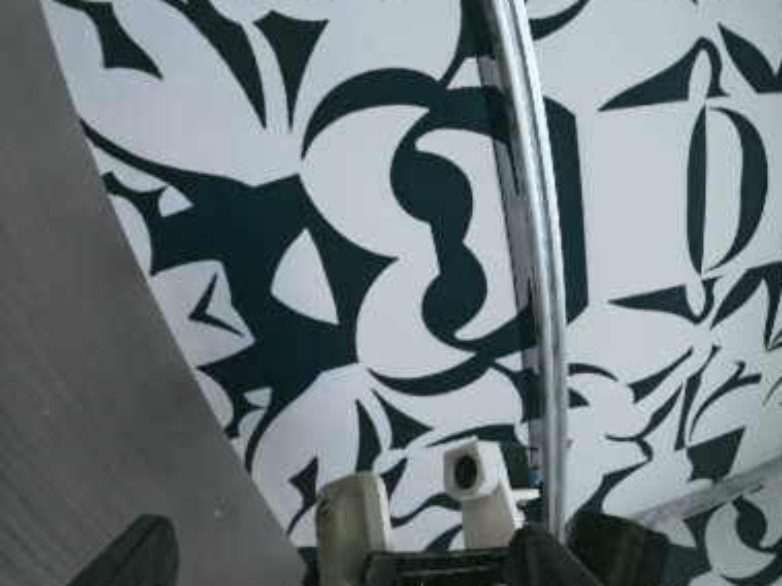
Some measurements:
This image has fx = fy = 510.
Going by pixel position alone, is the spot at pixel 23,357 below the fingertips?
no

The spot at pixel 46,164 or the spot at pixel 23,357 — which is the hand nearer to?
the spot at pixel 23,357

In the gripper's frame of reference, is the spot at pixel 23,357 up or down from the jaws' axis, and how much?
down: 5.7 cm

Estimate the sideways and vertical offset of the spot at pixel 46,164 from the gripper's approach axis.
left: 23.9 cm / up: 4.8 cm

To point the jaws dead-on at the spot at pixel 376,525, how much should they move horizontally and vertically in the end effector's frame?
right: 1.3 cm / down: 8.7 cm

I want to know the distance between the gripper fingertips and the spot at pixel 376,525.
about 11.9 cm

